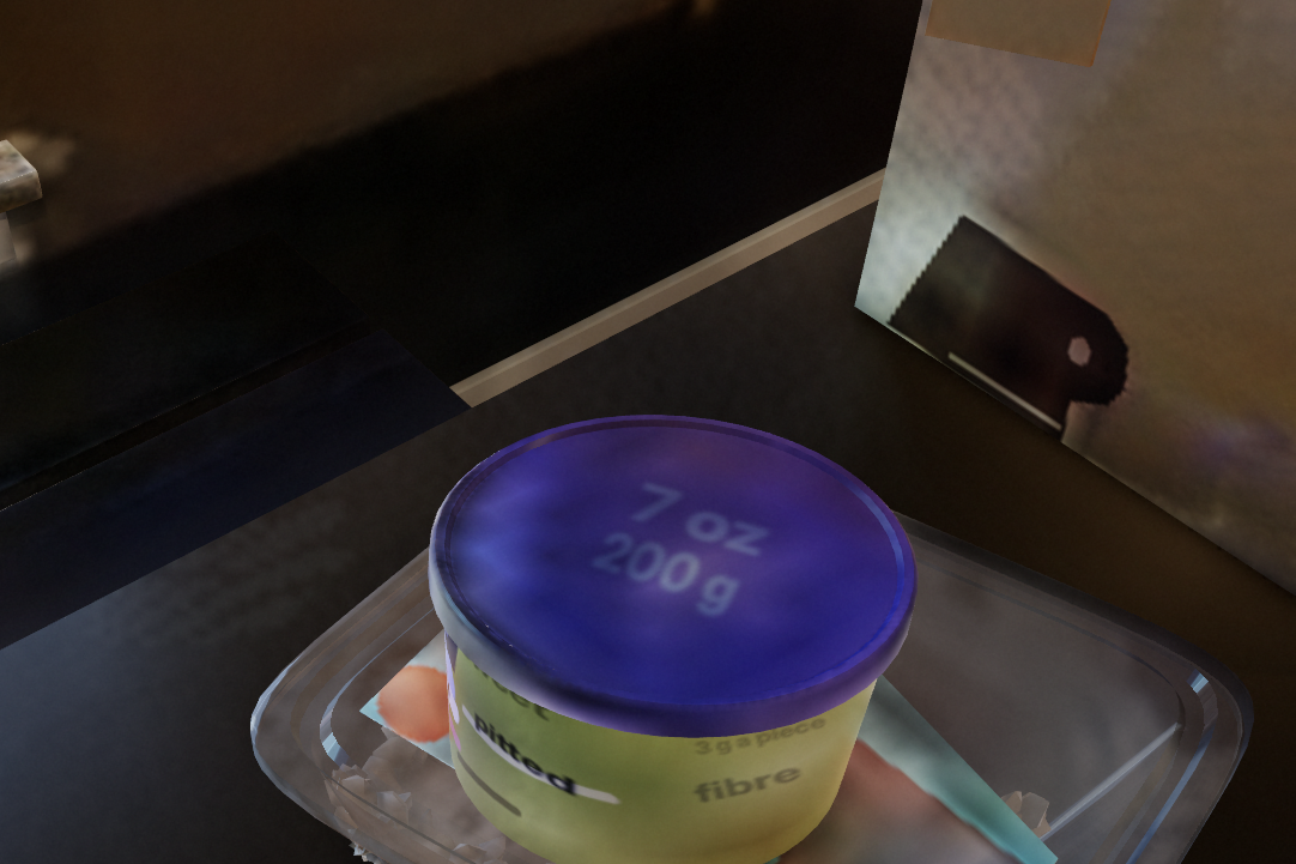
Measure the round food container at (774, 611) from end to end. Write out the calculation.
True size ≈ 9.4 cm
Endpoints: (430, 546), (913, 606)
Size in the image = √((913 - 430)² + (606 - 546)²) = 487 px
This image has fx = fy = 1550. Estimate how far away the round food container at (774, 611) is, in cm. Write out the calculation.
Distance from the camera = focal length · true size / size in the image = 1550 · 9.4 / 487 = 29.9 cm
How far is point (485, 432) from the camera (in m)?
0.51
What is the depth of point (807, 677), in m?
0.29
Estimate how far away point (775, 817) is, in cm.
31.7
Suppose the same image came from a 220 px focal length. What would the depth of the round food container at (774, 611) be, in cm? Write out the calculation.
Distance from the camera = focal length · true size / size in the image = 220 · 9.4 / 487 = 4.2 cm
